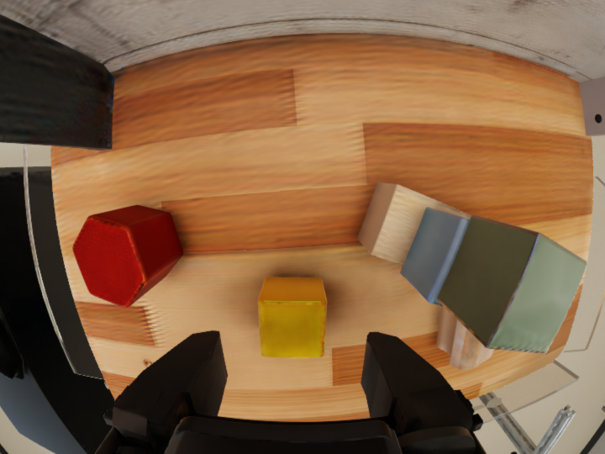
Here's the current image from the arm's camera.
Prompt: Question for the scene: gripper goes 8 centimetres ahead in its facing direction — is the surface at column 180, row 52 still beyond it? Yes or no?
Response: no

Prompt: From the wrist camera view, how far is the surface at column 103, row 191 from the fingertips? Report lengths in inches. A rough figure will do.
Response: 5 inches

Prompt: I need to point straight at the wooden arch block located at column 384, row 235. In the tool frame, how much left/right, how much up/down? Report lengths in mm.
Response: right: 35 millimetres; up: 42 millimetres

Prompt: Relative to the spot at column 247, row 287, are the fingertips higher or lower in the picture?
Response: lower

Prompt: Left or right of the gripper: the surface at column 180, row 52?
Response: left

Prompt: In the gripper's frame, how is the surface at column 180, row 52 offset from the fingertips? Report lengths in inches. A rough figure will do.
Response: left: 2 inches; up: 5 inches; forward: 2 inches

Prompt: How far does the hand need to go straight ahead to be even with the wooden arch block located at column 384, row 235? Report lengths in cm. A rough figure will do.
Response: 2 centimetres

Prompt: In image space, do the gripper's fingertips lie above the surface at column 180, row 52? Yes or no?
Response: no

